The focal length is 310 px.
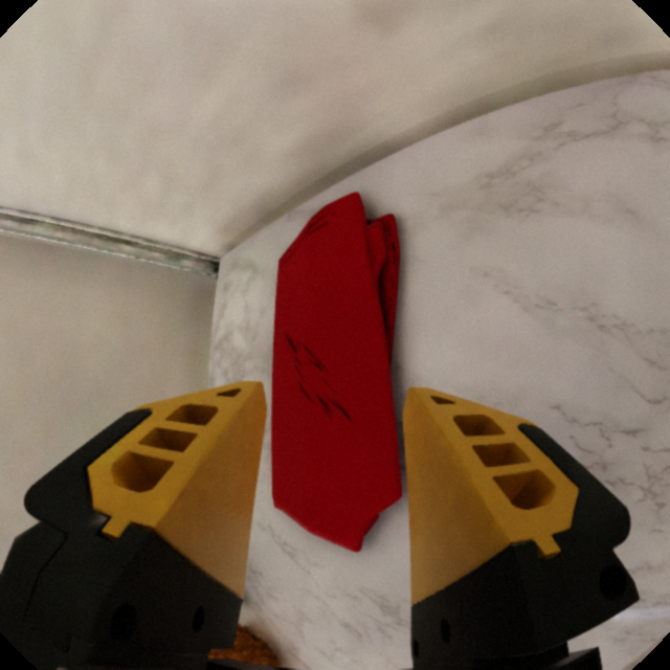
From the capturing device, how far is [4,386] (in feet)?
0.772

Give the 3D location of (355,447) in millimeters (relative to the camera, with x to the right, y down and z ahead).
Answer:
(12, 68, 179)

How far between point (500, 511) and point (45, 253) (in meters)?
0.521

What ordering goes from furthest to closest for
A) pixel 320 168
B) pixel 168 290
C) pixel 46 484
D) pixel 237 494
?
1. pixel 168 290
2. pixel 320 168
3. pixel 237 494
4. pixel 46 484

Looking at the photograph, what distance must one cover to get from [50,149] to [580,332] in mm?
419

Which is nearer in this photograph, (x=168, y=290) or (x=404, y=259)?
(x=404, y=259)

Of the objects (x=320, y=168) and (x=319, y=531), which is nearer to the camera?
(x=319, y=531)

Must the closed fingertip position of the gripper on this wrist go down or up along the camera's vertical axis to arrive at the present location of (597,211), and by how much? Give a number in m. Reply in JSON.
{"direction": "up", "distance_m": 0.078}

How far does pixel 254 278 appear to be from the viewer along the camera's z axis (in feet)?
1.086

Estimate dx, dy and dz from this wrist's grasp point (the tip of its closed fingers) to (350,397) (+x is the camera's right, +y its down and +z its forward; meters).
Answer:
(0.009, 0.020, 0.091)

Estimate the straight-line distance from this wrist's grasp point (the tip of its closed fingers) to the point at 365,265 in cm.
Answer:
11.7

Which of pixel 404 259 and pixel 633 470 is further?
pixel 404 259

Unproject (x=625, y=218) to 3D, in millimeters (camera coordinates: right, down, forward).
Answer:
(139, -56, 93)

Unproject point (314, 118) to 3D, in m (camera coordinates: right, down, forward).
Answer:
(-0.015, -0.162, 0.191)

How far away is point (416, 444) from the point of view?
0.077 metres

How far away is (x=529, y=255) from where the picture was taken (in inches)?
5.20

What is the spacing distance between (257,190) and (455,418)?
0.971 feet

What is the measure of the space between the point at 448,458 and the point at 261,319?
275 millimetres

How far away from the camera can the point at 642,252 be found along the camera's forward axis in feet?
0.288

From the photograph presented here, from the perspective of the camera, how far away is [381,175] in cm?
21.3

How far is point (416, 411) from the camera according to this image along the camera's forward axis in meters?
0.080

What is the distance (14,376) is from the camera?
24.8 cm

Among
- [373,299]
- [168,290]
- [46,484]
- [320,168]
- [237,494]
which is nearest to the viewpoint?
[46,484]

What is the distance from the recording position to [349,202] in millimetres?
213

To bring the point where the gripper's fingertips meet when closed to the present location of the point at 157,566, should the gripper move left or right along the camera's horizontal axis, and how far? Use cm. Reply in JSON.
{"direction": "left", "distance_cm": 2.4}

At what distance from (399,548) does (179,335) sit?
1.373 ft

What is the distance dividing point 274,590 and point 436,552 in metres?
0.306
